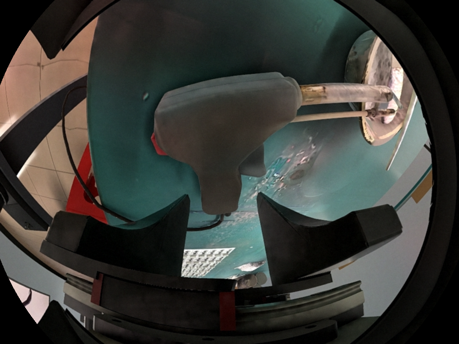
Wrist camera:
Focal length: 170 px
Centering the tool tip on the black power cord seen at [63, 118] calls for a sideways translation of 22.6 cm to the left.
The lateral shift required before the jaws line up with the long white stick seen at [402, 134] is 22.1 cm to the right.
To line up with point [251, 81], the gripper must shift right.
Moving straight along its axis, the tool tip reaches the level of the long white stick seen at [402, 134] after 3.0 cm.
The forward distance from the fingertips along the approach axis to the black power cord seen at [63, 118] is 7.8 cm.
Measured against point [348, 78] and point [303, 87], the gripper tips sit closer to point [303, 87].
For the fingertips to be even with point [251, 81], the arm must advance 0.8 cm.
